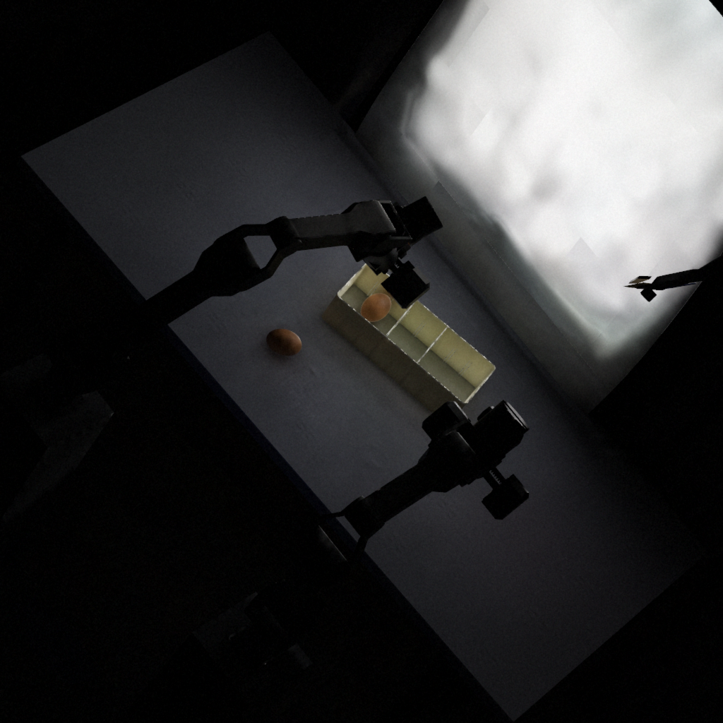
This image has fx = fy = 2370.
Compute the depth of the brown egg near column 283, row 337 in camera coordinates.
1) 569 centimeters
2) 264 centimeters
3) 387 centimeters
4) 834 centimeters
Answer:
3
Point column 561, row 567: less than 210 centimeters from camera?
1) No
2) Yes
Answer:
1
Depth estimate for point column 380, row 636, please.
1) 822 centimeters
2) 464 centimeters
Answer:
2
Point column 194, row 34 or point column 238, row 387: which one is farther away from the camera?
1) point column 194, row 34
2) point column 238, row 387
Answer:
1
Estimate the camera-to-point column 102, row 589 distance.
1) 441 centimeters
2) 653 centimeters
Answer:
1
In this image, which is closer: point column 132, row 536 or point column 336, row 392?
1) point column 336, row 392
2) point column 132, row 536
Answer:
1
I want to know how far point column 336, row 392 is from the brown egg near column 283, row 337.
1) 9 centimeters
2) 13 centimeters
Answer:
2
